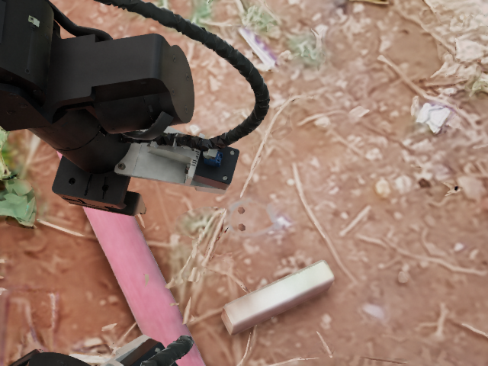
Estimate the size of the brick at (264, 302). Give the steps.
Physical size ~ 11.3 cm
Edge pixels: (223, 323), (331, 271)
Size in pixels = sqrt((331 - 223)**2 + (323 - 271)**2) = 120 px
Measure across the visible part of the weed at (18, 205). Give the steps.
Physical size ~ 4.4 cm
Edge pixels: (18, 178), (18, 222)
Size in pixels = 222 - 178 = 44 px
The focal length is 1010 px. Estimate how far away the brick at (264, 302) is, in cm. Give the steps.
Depth = focal length * physical size / size in pixels = 1010 * 11.3 / 120 = 95.1 cm
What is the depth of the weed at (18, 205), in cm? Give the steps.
Depth = focal length * physical size / size in pixels = 1010 * 4.4 / 44 = 101.0 cm
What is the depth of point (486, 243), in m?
1.00
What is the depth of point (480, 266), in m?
0.99
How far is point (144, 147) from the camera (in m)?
0.81
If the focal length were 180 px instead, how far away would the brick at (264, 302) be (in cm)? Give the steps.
Depth = focal length * physical size / size in pixels = 180 * 11.3 / 120 = 17.0 cm
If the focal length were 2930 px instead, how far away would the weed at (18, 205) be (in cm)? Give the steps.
Depth = focal length * physical size / size in pixels = 2930 * 4.4 / 44 = 293.0 cm
